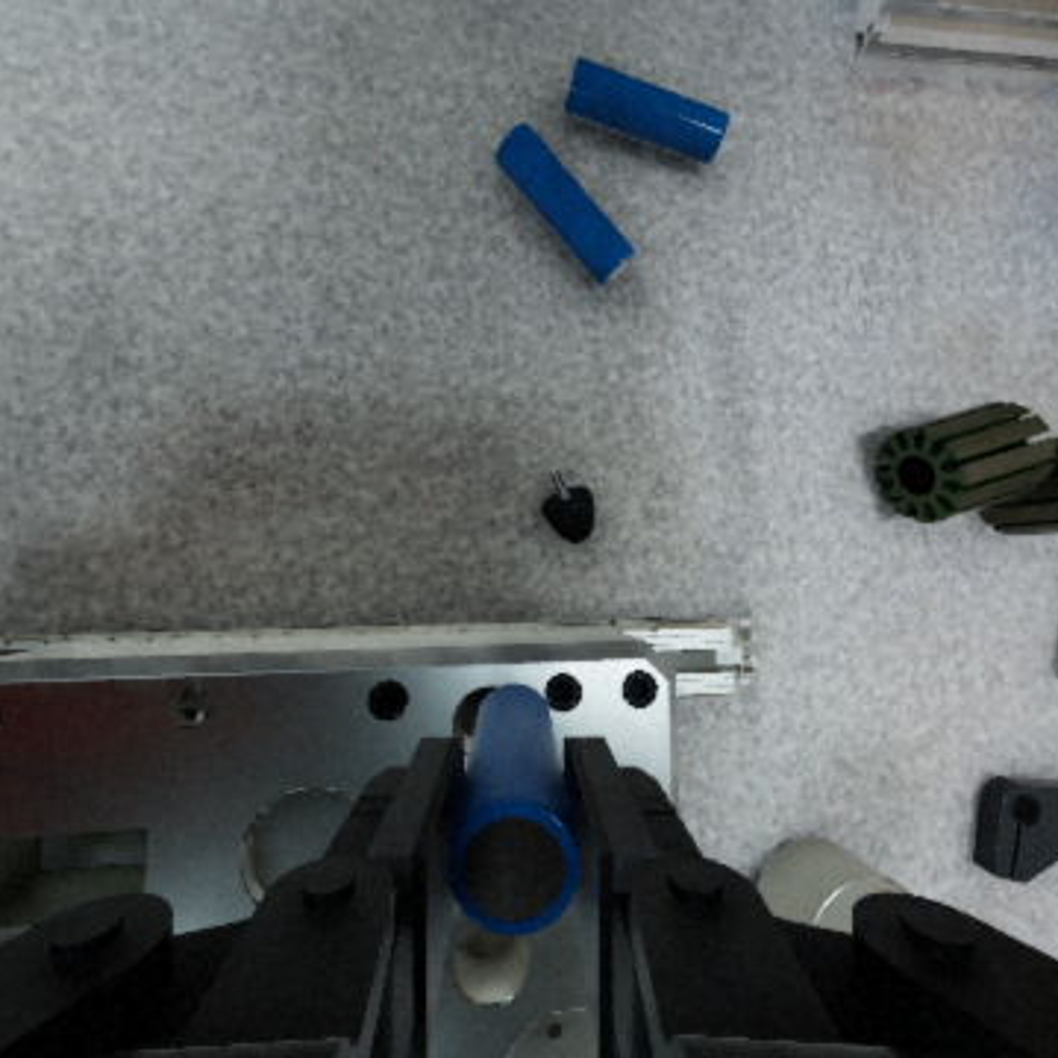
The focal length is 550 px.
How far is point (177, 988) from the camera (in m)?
0.05
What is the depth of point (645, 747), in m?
0.15
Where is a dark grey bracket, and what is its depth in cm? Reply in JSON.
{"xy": [1027, 844], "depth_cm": 22.0}
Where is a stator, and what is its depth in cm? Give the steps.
Position in the image: (930, 492)
Endpoints: (949, 414), (980, 507)
Span in the image = sqrt((980 - 949)**2 + (507 - 414)**2) = 98 px
Actual span ~ 3.8 cm
Distance = focal length * actual span / span in the image = 550 * 3.8 / 98 = 21.3 cm
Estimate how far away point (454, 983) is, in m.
0.14
